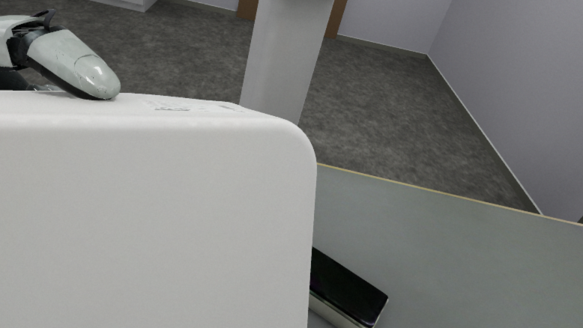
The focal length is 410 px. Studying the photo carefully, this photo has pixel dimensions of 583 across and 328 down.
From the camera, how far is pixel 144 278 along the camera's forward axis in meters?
0.221

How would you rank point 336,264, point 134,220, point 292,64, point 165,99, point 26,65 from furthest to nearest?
point 292,64
point 336,264
point 165,99
point 26,65
point 134,220

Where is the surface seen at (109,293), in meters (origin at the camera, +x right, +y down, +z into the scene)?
(-0.096, 0.068, 0.212)

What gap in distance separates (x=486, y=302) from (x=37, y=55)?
1.689 feet

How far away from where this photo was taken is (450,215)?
0.627 meters

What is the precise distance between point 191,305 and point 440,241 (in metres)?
0.422

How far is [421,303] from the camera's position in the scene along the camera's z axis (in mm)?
475

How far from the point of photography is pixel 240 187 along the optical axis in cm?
24.5

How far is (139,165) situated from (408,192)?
51.0cm

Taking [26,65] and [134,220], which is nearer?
[134,220]

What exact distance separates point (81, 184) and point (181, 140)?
55 mm

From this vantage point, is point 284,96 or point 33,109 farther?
point 284,96

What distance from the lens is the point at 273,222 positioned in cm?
26.2

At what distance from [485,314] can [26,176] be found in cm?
48.6

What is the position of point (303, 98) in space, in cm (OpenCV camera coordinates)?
(2.8, -16.0, 101.9)

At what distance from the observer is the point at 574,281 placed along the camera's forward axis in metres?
0.575

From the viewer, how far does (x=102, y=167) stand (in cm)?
20.1

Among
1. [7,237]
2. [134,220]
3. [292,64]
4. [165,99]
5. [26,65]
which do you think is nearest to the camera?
[7,237]

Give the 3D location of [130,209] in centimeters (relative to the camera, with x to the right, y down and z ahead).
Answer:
(-8.5, 2.4, 21.1)

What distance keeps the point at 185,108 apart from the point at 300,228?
107mm

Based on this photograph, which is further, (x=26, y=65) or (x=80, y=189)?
(x=26, y=65)

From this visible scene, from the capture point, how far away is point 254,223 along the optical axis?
10.03 inches

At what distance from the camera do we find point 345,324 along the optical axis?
410 mm
